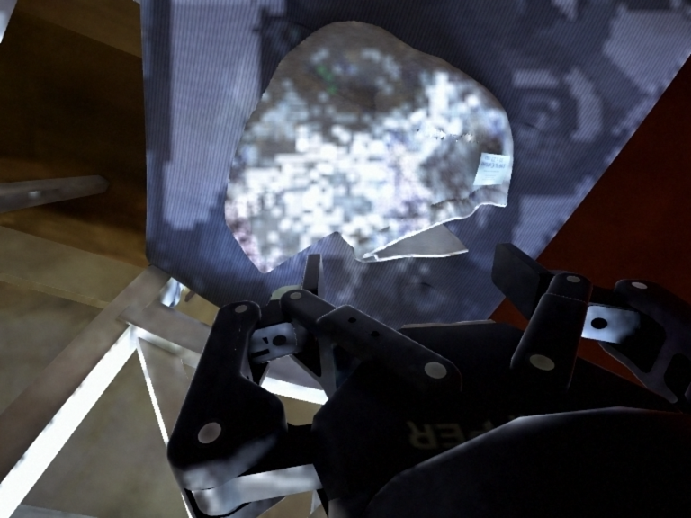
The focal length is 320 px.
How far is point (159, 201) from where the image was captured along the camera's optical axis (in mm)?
289

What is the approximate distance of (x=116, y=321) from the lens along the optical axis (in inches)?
10.33

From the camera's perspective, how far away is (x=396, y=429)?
67 mm

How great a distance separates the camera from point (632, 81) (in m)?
0.257

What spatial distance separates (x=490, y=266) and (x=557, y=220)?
7.2cm

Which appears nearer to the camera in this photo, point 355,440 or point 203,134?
point 355,440

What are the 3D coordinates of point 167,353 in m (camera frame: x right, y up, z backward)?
(-0.153, -0.082, -0.273)

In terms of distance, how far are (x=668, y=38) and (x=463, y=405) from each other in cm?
35.2

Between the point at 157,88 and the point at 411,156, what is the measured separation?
217mm

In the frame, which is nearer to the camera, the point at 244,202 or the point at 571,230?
the point at 244,202

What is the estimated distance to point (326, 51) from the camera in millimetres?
208

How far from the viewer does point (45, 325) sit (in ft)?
1.910

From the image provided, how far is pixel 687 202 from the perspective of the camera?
0.345 metres

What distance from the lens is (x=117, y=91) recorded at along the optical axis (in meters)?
0.671

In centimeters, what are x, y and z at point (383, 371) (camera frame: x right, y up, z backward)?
(0.9, -2.8, -7.8)

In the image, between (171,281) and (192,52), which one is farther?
(171,281)

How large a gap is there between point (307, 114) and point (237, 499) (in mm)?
185
